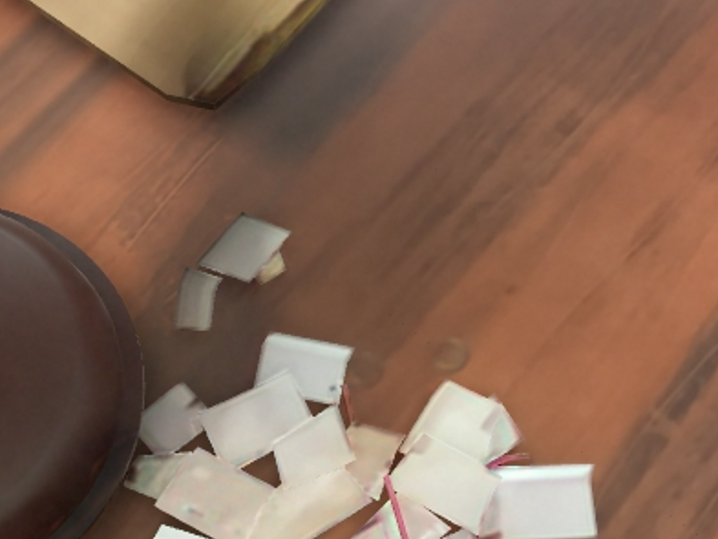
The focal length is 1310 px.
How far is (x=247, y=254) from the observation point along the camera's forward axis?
45.9 centimetres

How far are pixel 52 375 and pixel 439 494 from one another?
0.127m

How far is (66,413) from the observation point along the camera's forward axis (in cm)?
39.6

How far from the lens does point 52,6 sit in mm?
498

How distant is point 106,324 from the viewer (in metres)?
0.423

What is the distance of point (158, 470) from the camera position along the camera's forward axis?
16.77 inches

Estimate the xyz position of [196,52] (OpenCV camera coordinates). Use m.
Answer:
(-0.060, -0.080, 0.490)

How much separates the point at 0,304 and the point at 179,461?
0.249 feet

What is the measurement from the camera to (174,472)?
42.6 cm

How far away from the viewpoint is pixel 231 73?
486mm

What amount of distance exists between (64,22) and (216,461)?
0.180 meters

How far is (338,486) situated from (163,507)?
0.185 feet

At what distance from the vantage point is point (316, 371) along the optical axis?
44.2 centimetres

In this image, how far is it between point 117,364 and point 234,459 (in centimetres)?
4.9

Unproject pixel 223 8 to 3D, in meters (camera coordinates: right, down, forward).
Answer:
(-0.051, -0.098, 0.499)

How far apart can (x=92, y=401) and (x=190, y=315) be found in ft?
0.192

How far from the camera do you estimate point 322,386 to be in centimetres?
44.0

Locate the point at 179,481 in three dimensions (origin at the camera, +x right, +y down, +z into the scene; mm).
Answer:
(-58, 68, 422)
